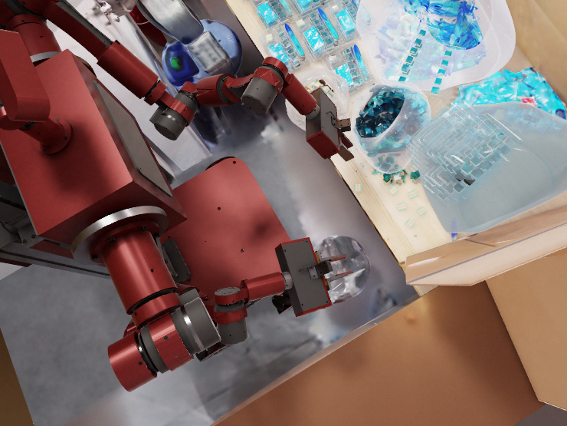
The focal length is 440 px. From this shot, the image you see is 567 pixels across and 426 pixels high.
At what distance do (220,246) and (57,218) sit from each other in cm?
97.6

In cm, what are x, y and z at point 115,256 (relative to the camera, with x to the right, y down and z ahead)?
(-28.8, 7.5, 74.9)

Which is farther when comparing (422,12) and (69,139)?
(422,12)

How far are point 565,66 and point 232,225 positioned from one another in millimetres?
1176

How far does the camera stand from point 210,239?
1.691 m

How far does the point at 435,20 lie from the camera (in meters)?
1.302

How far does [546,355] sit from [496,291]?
19.3 cm

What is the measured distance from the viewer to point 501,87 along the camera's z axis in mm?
1242

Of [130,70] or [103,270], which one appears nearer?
[130,70]

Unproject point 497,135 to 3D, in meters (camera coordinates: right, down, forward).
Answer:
(0.495, -0.179, 1.005)

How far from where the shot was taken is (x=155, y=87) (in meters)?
1.049

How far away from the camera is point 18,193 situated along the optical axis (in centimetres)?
85.3

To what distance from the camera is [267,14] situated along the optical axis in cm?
137.6

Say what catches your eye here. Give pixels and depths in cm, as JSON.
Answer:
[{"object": "translucent container", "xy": [438, 67], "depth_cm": 119.9}]

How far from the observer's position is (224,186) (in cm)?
173.8

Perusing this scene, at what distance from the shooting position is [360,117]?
125.1 cm

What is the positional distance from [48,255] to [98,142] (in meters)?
0.438

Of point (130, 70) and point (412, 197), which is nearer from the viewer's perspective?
point (130, 70)
